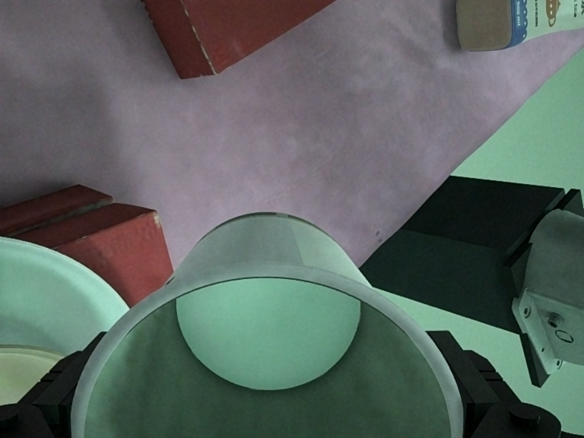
Query: depth check: point (x=392, y=162) vs point (x=318, y=46), which is farther
Result: point (x=392, y=162)
Query: Does the camera see point (x=534, y=318) from a shorter distance than point (x=195, y=216)? True or false?
Result: false
Query: Point (x=288, y=314) is how far from the camera?
Result: approximately 0.183 metres
Query: How far off is point (x=347, y=170) from whoever took this picture?
Result: approximately 0.523 metres
Query: Compute the depth of point (x=362, y=300) in camera coordinates.
Result: approximately 0.110 metres
